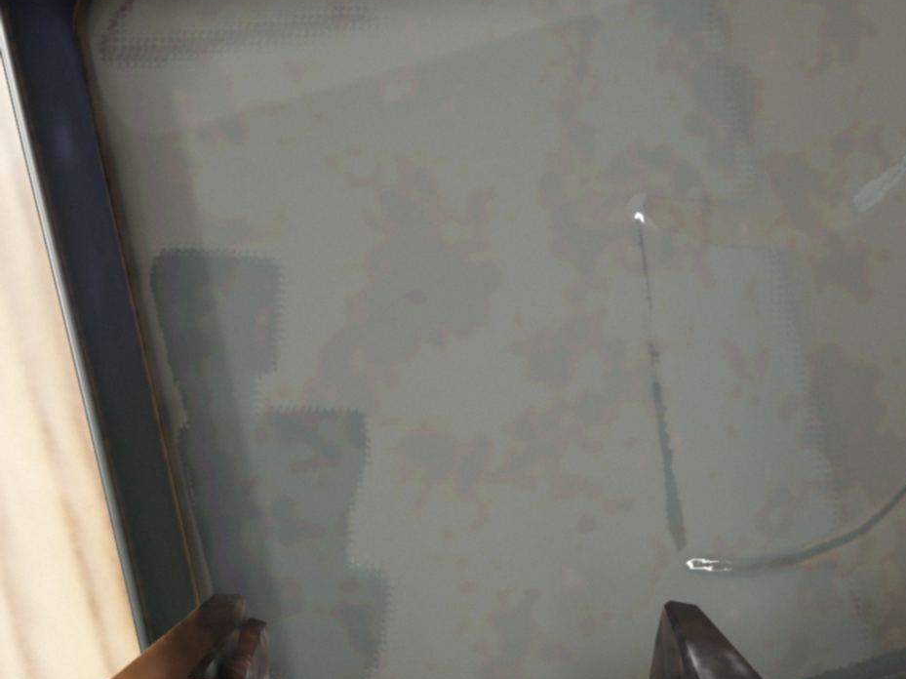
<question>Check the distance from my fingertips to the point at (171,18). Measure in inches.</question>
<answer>5.1 in.</answer>
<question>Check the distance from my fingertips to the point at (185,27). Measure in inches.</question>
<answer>5.1 in.</answer>
